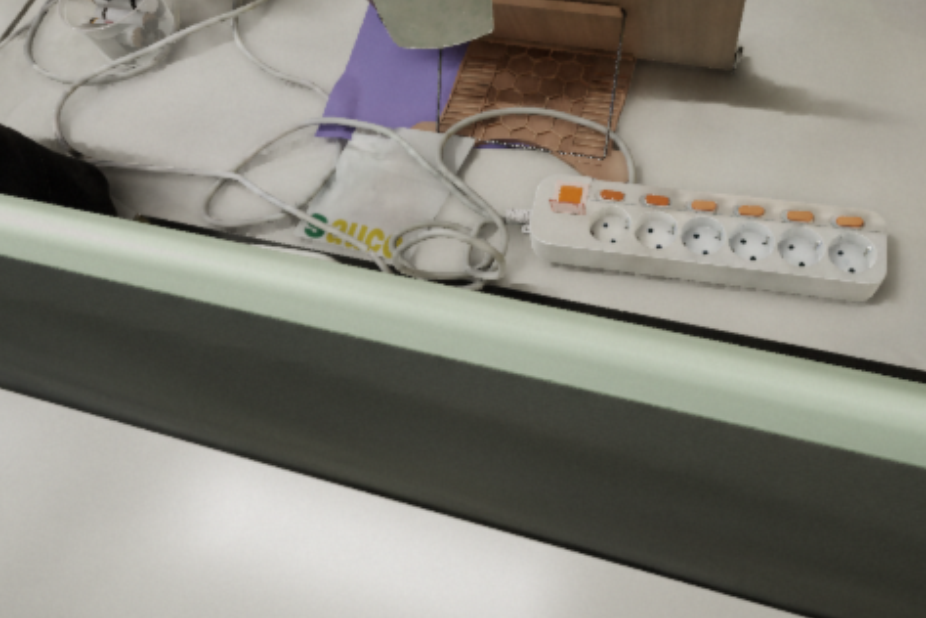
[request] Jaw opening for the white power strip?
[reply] I'd say 8.2 cm.
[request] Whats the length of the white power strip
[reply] I make the white power strip about 34.0 cm.
